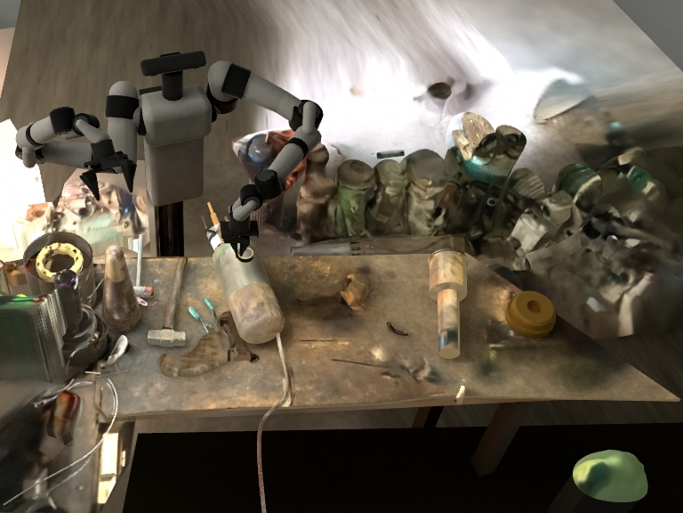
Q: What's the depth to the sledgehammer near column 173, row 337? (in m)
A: 2.49 m.
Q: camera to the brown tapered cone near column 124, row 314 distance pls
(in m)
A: 2.47 m.
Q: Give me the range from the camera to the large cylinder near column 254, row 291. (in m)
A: 2.51 m.
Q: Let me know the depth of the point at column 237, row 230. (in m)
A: 2.40 m.
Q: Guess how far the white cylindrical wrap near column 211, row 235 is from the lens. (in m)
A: 2.68 m.
